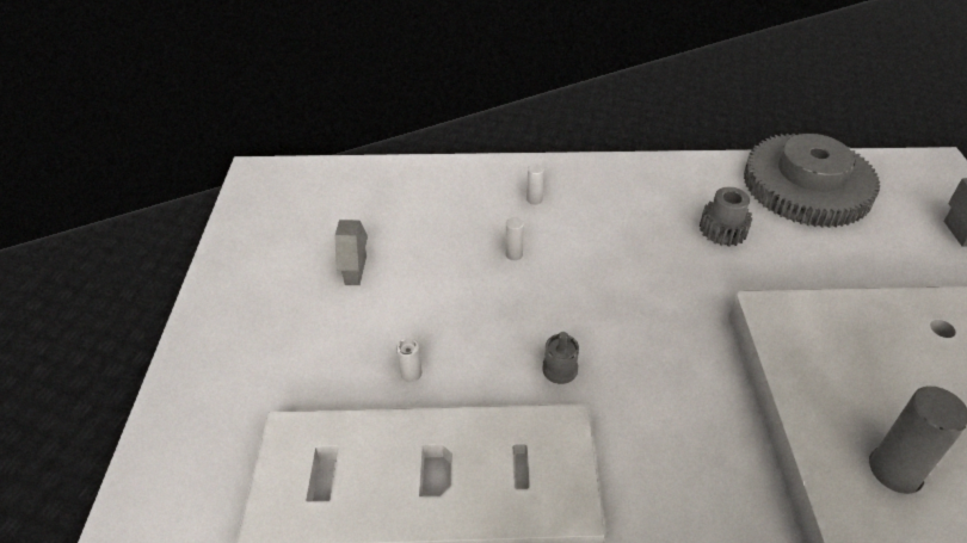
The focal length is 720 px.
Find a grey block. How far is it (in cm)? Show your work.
Position in the image: (355, 241)
Opposite edges: (350, 219), (350, 285)
Size in the image = 285 - 219 = 66 px
True size ≈ 2.9 cm
Depth = focal length · true size / size in the image = 720 · 2.9 / 66 = 31.6 cm
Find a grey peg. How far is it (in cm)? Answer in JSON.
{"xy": [909, 463], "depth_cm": 22.1}
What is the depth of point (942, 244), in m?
0.334
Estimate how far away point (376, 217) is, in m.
0.343
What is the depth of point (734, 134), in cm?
40.6
